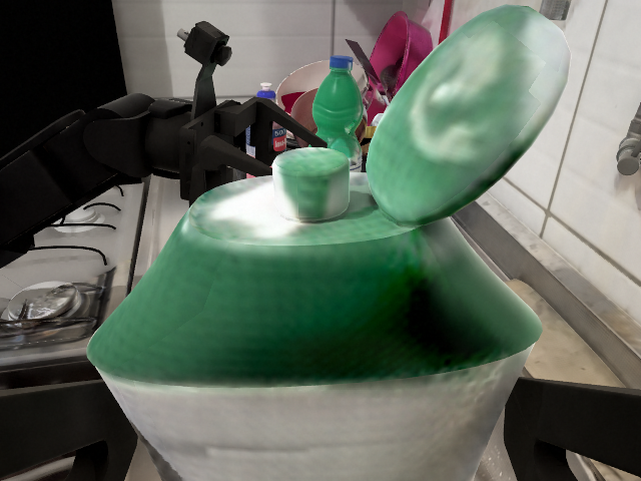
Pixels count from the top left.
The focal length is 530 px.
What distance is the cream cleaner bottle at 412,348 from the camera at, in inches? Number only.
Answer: 3.0
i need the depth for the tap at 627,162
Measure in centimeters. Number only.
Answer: 48.8
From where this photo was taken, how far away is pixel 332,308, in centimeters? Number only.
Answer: 7.0
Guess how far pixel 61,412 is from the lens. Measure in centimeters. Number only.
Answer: 7.7
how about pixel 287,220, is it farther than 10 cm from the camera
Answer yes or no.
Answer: No
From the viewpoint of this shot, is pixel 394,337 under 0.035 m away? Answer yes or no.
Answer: No
